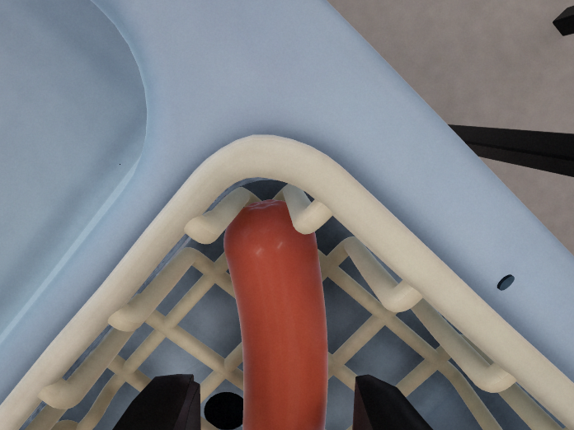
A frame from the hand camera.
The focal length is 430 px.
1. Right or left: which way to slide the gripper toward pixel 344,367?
right
